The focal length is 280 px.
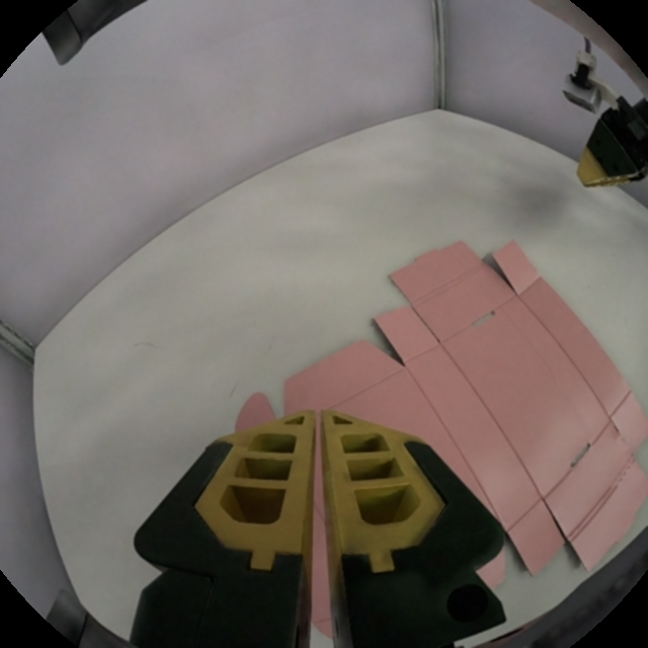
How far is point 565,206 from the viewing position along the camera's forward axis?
0.958 feet

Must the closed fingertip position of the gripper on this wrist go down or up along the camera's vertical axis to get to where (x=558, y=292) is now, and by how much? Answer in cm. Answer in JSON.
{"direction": "up", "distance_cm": 6.7}

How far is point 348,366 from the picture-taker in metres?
0.207

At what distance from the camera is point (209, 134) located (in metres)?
0.367

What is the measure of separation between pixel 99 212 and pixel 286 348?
391 mm

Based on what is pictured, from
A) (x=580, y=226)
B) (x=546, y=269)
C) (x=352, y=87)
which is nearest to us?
(x=546, y=269)

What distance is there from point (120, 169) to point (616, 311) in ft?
2.250

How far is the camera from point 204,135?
1.190ft

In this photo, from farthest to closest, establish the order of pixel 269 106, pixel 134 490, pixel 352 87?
pixel 352 87
pixel 269 106
pixel 134 490

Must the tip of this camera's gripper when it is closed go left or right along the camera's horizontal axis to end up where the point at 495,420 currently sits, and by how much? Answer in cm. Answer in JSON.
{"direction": "right", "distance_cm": 12.5}

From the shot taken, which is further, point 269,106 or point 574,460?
point 269,106

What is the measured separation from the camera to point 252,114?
39.0cm

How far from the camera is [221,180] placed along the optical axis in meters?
0.440

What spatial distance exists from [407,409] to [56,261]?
1.761 ft

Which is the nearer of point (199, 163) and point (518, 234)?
point (518, 234)

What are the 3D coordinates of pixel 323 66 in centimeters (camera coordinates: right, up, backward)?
(-0.1, 51.0, -38.9)

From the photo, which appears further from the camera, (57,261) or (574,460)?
(57,261)

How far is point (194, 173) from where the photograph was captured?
39.8 cm

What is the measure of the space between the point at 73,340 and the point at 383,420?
16.59 inches

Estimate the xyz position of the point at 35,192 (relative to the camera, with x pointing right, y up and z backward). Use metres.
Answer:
(-0.423, 0.193, -0.220)

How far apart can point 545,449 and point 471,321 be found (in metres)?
0.123

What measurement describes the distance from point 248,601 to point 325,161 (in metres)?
0.511

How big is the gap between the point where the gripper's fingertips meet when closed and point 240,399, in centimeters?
13.7

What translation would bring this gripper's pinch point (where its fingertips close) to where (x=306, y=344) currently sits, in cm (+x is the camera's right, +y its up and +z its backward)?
(-1.3, 1.6, -13.7)

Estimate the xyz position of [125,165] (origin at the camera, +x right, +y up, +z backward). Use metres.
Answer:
(-0.307, 0.245, -0.307)

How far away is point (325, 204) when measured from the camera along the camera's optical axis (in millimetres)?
345

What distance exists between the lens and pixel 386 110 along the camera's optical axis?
21.84 inches
